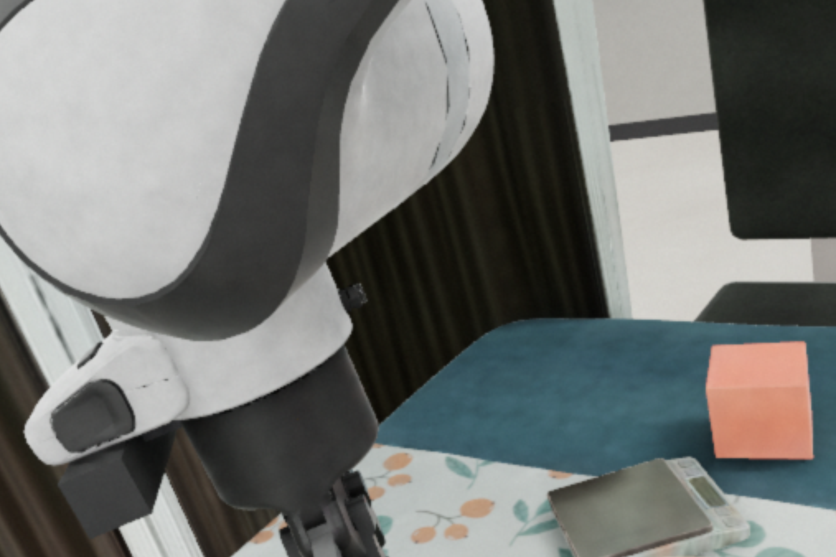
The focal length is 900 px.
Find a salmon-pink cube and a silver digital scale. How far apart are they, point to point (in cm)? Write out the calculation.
Salmon-pink cube: pixel (775, 404), depth ≈ 68.8 cm
Silver digital scale: pixel (666, 490), depth ≈ 68.0 cm
Difference in the image plane ≈ 10.6 cm
Depth difference = 68.8 - 68.0 = 0.8 cm
Total distance = √(difference in the image plane² + depth difference²) = √(10.6² + 0.8²) = 10.6 cm
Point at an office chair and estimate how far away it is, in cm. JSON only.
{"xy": [797, 99], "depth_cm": 143.9}
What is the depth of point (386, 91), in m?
0.236
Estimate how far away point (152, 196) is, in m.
0.194
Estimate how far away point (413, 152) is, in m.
0.261
